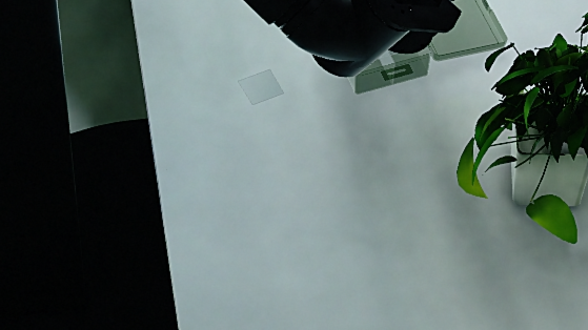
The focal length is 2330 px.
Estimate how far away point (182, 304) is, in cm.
304.9
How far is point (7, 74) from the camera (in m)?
3.138
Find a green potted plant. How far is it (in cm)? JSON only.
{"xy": [549, 122], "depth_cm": 308.2}
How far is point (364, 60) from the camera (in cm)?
270.2
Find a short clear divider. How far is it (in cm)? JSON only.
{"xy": [266, 80], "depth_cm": 329.3}
